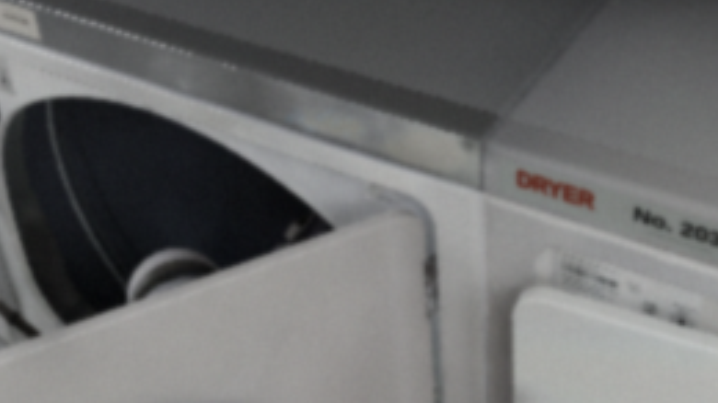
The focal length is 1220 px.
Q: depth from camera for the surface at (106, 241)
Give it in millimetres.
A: 1554
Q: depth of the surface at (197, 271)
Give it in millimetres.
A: 1118
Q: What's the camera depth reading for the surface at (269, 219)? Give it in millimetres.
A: 1731
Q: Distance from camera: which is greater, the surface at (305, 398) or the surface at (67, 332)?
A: surface at (305, 398)
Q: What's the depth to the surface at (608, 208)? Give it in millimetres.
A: 821
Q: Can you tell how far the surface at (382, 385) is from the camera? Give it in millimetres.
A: 1019
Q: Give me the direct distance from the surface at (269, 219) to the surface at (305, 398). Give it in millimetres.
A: 759
